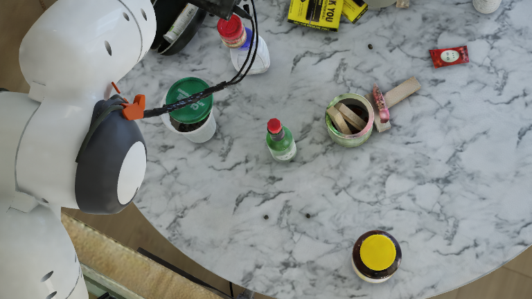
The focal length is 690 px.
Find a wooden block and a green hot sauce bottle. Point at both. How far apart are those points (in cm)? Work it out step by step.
Wooden block: pixel (392, 99), depth ~ 129.5 cm
Green hot sauce bottle: pixel (285, 151), depth ~ 122.6 cm
Difference across the image ~ 22.5 cm
Depth difference = 129.5 - 122.6 = 6.9 cm
Distance = sqrt(difference across the image**2 + depth difference**2) = sqrt(22.5**2 + 6.9**2) = 23.5 cm
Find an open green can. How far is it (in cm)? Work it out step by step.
Location: (343, 98)
Edge pixels: (349, 92), (349, 147)
Apparent size = 147 - 92 = 55 px
Actual size ~ 10.3 cm
Distance = focal length * actual size / apparent size = 690 * 10.3 / 55 = 129.2 cm
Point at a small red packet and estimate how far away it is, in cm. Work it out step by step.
Location: (441, 61)
Edge pixels: (432, 59), (468, 54)
Apparent size = sqrt((468 - 432)**2 + (59 - 54)**2) = 36 px
Actual size ~ 6.8 cm
Distance = focal length * actual size / apparent size = 690 * 6.8 / 36 = 130.3 cm
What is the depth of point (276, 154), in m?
1.24
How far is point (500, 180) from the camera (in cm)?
124.7
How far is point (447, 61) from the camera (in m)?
1.31
